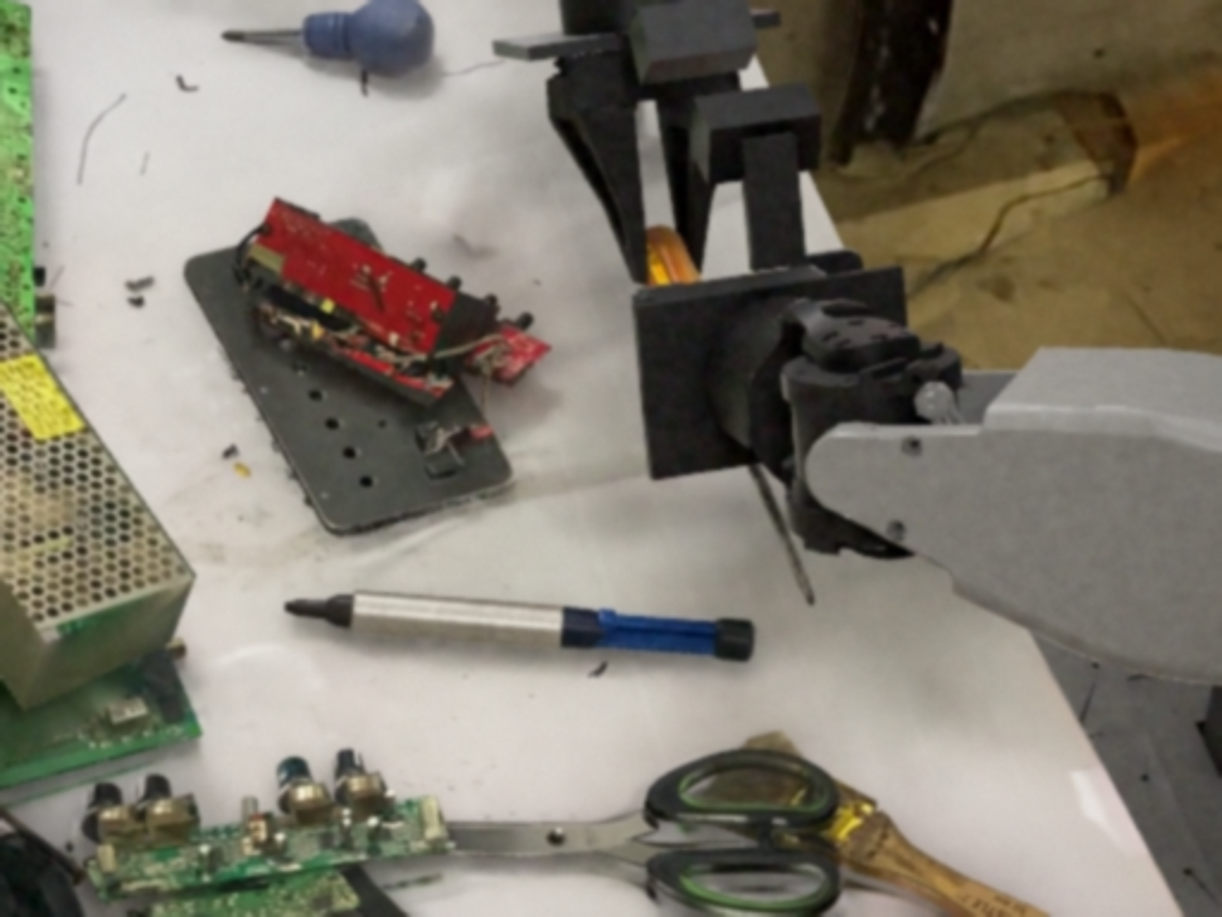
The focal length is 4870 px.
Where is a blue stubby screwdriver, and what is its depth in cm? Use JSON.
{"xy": [409, 29], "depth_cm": 216.4}
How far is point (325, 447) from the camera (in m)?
2.011
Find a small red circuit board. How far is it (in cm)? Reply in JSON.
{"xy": [514, 366], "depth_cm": 203.2}
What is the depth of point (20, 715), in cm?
189.6
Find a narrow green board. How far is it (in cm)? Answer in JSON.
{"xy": [115, 825], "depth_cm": 184.5}
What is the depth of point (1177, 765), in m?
2.386
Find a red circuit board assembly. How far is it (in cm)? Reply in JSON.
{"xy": [318, 271], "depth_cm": 203.0}
